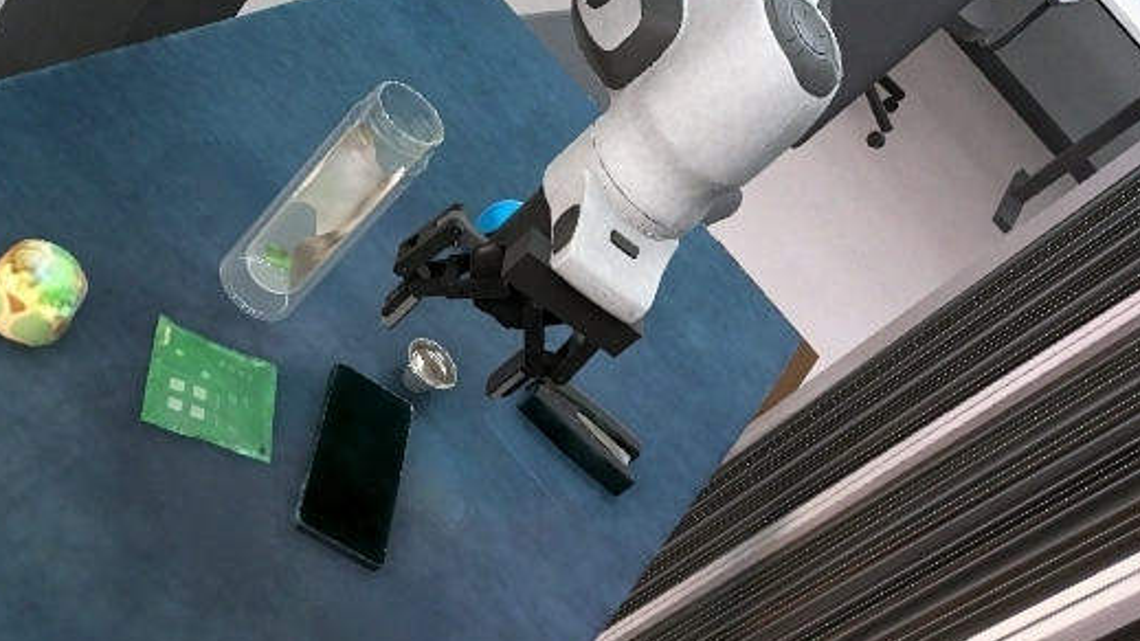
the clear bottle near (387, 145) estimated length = 20 cm
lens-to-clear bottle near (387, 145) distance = 87 cm
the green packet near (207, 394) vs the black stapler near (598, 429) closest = the green packet
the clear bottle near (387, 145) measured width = 6 cm
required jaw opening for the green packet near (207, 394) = 9 cm
